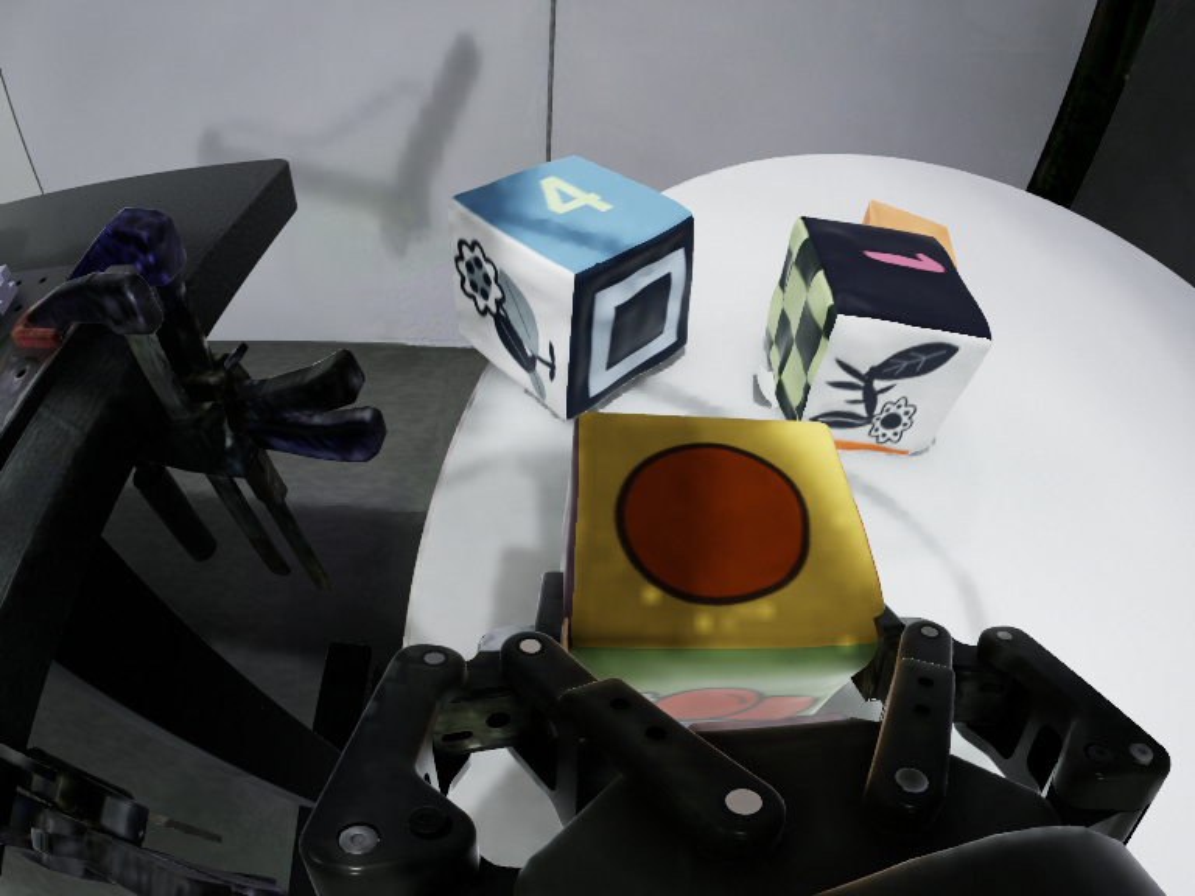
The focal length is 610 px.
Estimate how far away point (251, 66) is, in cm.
81.9
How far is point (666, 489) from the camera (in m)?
0.153
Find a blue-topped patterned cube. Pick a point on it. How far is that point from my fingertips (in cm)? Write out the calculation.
Where the fingertips would meet: at (696, 588), depth ~ 17.1 cm
Blue-topped patterned cube: at (584, 301), depth ~ 22.2 cm
Forward = object depth - fingertip depth = 22.2 - 17.1 = 5.1 cm
Right of the fingertips ~ -3.3 cm
Down from the fingertips ~ -9.5 cm
Straight-line distance = sqrt(forward**2 + right**2 + down**2) = sqrt(5.1**2 + (-3.3)**2 + (-9.5)**2) = 11.3 cm
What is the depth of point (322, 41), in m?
0.806
